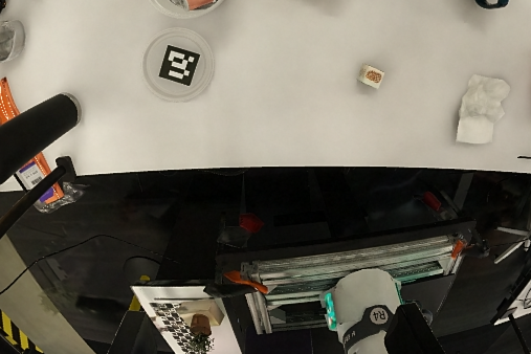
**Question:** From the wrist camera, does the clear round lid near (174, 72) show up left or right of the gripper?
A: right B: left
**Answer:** B: left

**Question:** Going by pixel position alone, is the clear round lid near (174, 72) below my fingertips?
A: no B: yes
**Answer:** A: no

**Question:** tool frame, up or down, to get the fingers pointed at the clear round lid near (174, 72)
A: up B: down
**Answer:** A: up

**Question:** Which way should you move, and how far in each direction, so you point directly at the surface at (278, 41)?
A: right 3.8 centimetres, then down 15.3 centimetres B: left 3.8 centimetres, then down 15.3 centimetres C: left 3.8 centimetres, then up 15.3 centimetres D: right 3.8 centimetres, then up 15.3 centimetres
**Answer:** D: right 3.8 centimetres, then up 15.3 centimetres

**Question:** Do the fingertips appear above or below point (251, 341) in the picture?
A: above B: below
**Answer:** A: above

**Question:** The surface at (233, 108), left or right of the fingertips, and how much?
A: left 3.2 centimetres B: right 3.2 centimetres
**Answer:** A: left 3.2 centimetres

